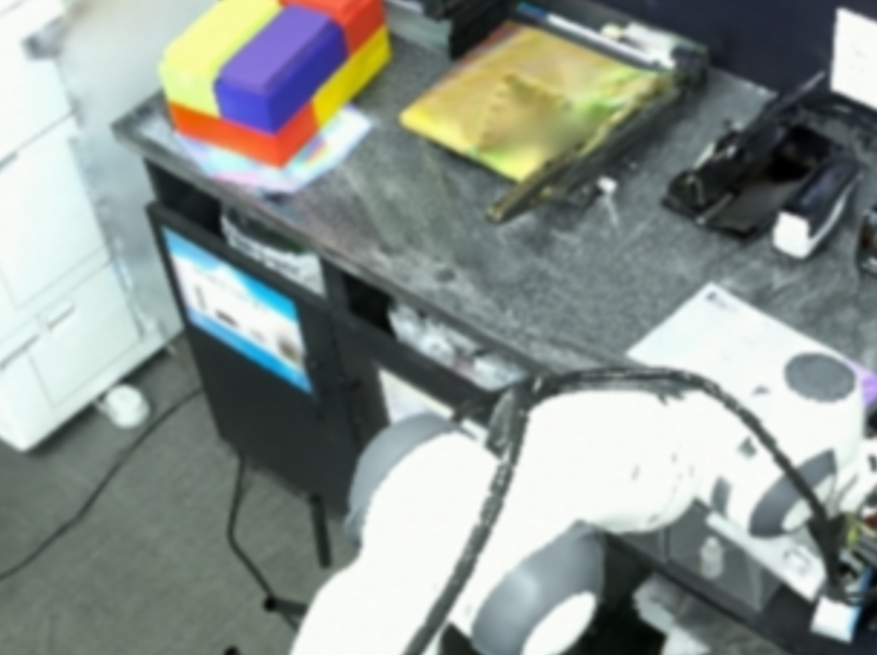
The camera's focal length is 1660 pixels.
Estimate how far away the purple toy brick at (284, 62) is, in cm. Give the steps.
True size ~ 21.0 cm
Opposite edges: (227, 120), (330, 17)
Size in the image = sqrt((330 - 227)**2 + (120 - 17)**2) = 146 px
Depth = focal length * true size / size in the image = 1660 * 21.0 / 146 = 238.8 cm
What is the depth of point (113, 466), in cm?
313.1
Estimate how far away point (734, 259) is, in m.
2.233
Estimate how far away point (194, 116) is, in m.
2.421
